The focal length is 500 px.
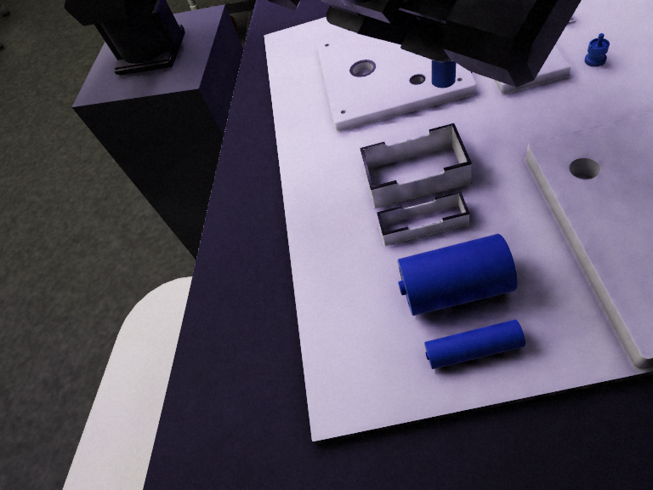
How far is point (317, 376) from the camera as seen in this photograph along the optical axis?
28.5 centimetres

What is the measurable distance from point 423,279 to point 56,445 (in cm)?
130.8

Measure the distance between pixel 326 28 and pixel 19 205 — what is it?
1.725 m

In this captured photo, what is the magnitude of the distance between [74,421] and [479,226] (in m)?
1.291

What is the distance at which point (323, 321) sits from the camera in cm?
30.3

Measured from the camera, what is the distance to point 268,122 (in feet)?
1.395

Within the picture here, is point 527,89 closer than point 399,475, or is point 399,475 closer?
point 399,475

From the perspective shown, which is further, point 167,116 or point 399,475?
point 167,116

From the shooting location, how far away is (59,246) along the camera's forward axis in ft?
5.374

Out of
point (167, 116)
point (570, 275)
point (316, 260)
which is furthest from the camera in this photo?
point (167, 116)

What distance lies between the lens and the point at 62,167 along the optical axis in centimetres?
186.8

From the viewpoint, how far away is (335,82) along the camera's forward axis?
1.347ft

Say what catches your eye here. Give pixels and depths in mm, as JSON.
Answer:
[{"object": "thin blue cylinder", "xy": [511, 334], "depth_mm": 259}, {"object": "thick blue cylinder", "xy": [427, 289], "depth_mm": 268}]

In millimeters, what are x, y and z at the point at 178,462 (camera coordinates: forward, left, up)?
(281, 83, -121)

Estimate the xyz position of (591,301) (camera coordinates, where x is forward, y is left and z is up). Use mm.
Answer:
(274, -144, -31)

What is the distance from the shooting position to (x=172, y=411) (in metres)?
0.299

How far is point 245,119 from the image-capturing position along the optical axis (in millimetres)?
434

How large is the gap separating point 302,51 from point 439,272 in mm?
283
